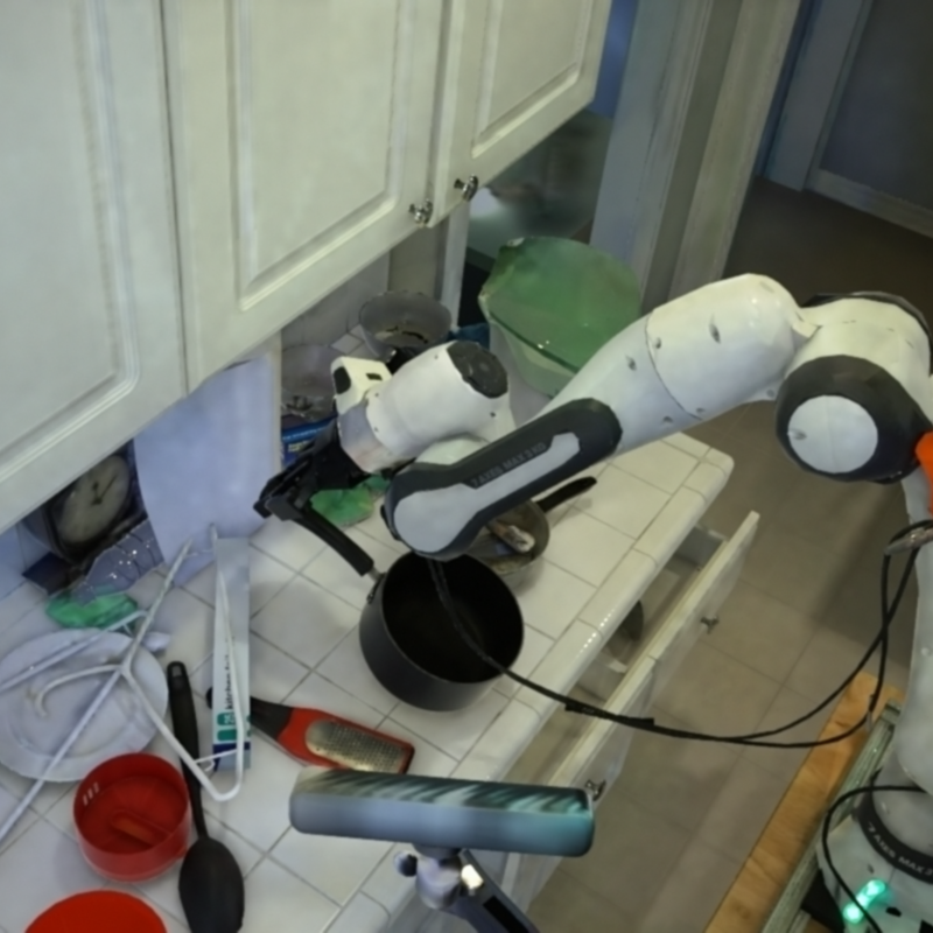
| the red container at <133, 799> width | 0.13 meters |
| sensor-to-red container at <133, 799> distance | 1.36 meters |
